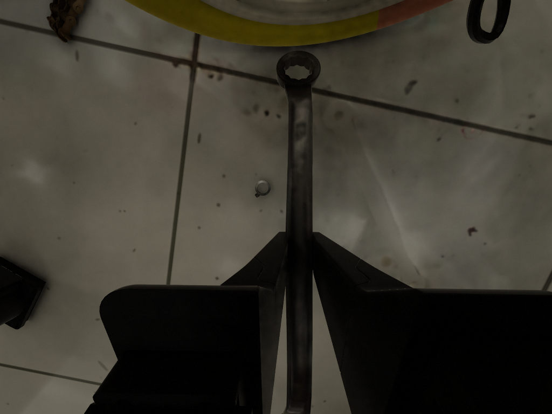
The rusty brown chain at pixel (59, 9) is the target. How far do I shift sideways and vertically to align?

19.9 centimetres left / 15.0 centimetres up

Tell me whether the jaws would still fall short of the rusty brown chain at pixel (59, 9) once pushed 7 centimetres along their axis. Reply YES or NO.

YES

